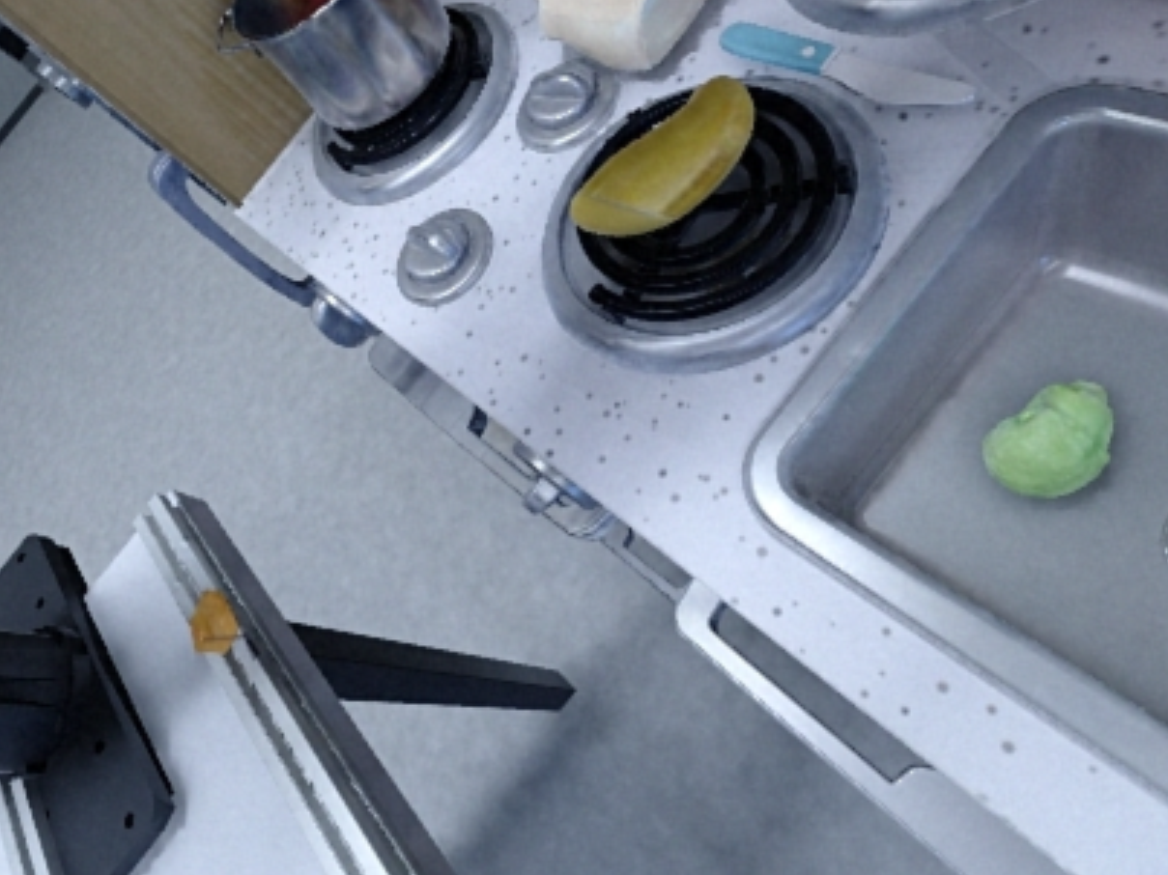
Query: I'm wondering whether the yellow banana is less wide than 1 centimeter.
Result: No.
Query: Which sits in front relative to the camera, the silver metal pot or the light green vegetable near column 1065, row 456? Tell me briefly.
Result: The light green vegetable, by the look of it.
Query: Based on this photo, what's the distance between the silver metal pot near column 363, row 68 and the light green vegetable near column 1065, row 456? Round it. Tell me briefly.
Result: approx 33 centimeters
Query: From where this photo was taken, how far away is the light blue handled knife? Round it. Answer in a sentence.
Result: That's 25 centimeters.
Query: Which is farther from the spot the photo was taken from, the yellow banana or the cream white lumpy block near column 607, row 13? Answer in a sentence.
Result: The farther one is the cream white lumpy block.
